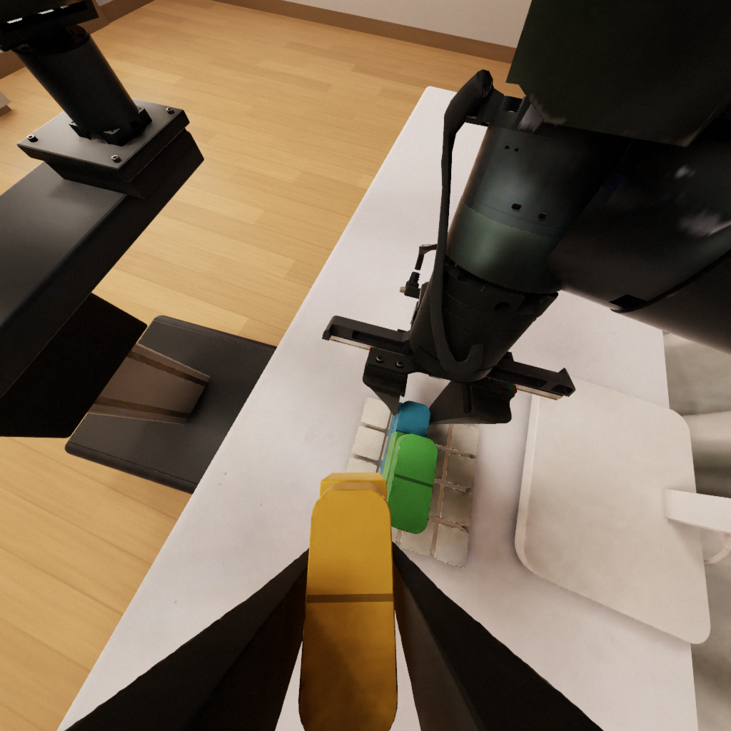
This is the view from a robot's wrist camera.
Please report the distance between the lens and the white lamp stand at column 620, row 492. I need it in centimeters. 22.5 cm
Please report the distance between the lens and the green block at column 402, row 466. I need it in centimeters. 15.4 cm
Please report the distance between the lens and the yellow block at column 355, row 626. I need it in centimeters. 6.7 cm
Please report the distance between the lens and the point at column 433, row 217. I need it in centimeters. 37.7 cm
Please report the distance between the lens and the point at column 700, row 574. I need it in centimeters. 20.4 cm
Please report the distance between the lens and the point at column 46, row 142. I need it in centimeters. 23.4 cm
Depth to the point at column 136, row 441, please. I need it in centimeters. 69.7 cm
